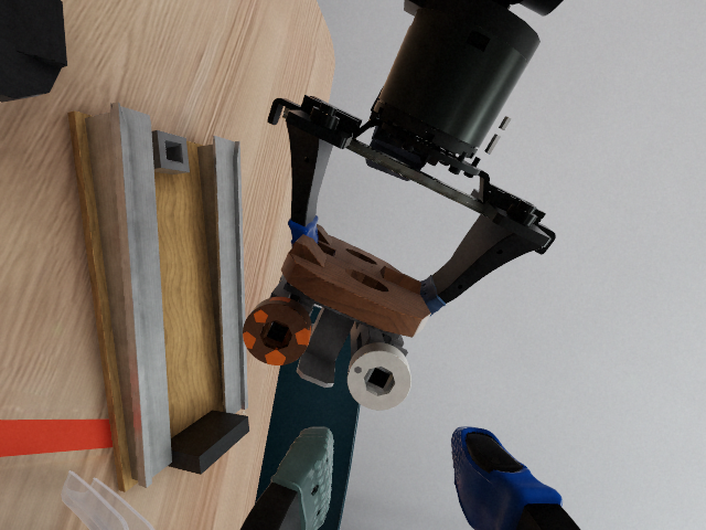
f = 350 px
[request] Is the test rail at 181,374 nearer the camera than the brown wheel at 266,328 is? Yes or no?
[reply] No
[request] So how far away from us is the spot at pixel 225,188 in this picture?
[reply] Along the camera's viewing axis, the spot at pixel 225,188 is 31.6 centimetres out.
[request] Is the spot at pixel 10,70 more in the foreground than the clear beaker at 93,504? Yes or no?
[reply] Yes
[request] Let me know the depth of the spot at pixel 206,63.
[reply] The spot at pixel 206,63 appears at a camera distance of 34.9 centimetres.
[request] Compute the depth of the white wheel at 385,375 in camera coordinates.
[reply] The z-distance from the camera to the white wheel at 385,375 is 18.4 centimetres.
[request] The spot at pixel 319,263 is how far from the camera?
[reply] The spot at pixel 319,263 appears at a camera distance of 16.6 centimetres.
